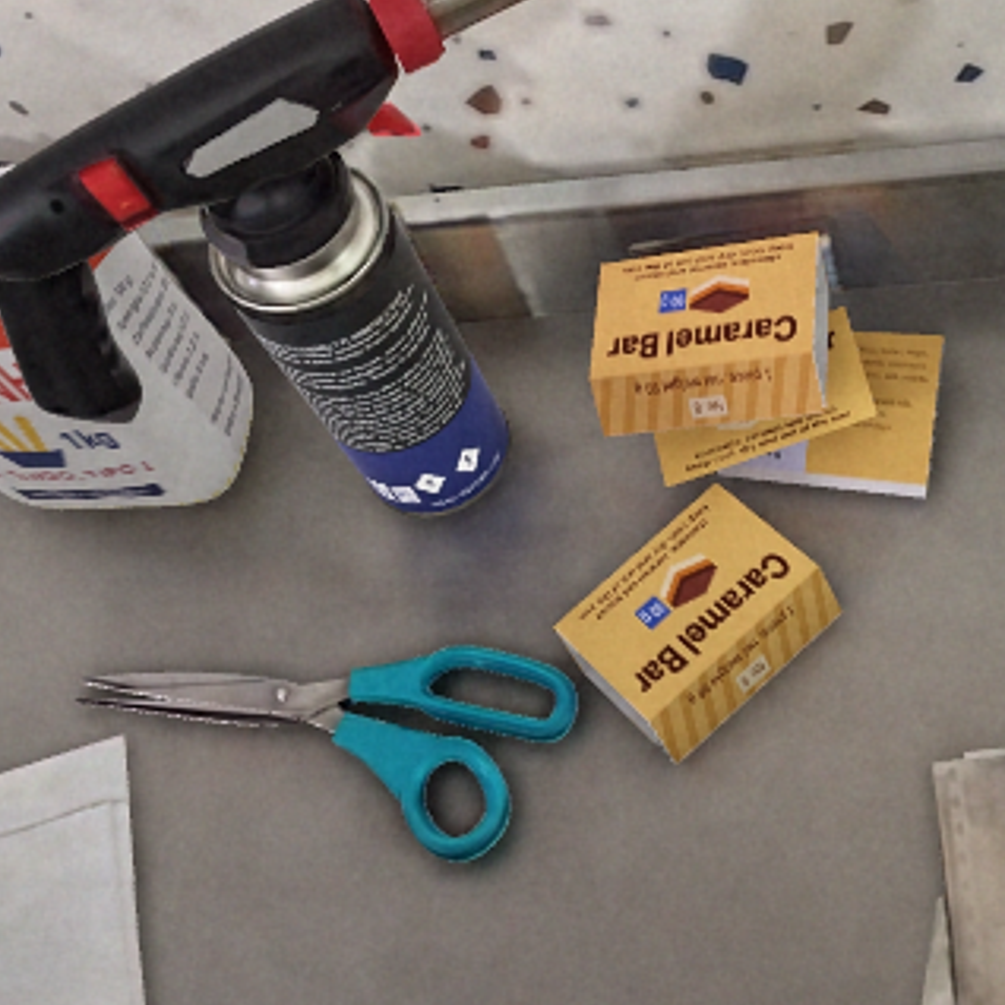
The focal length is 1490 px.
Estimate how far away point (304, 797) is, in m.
0.619
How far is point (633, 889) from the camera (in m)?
0.580
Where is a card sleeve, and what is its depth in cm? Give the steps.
Location: (747, 333)
Edges: (591, 347), (827, 321)
Size in pixels = sqrt((827 - 591)**2 + (347 - 321)**2) = 237 px
Physical size ~ 9.7 cm
Distance from the camera = focal length * physical size / size in pixels = 1490 * 9.7 / 237 = 61.0 cm
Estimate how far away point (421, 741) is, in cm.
61.1
